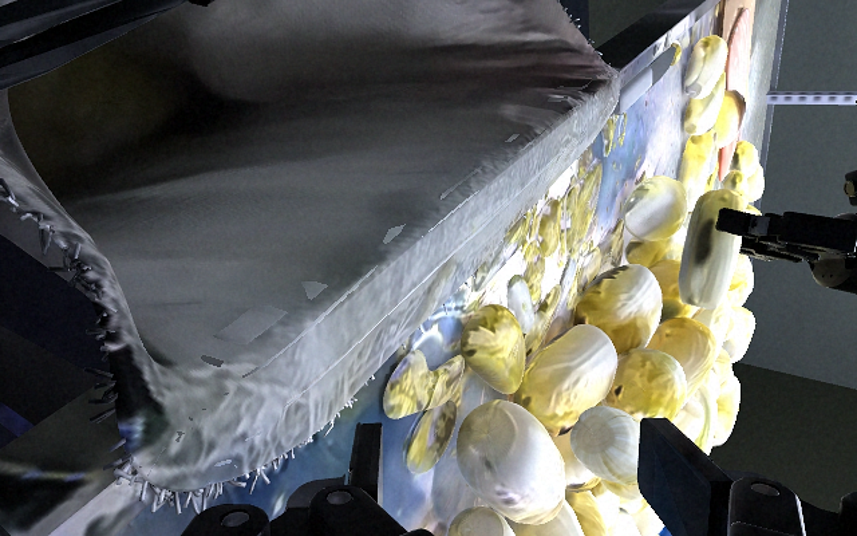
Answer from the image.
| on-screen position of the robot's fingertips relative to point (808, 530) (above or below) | above |
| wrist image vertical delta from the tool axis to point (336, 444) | down 7.3 centimeters |
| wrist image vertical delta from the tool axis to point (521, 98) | up 14.5 centimeters |
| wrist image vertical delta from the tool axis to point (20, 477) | down 2.9 centimeters |
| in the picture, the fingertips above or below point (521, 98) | below |
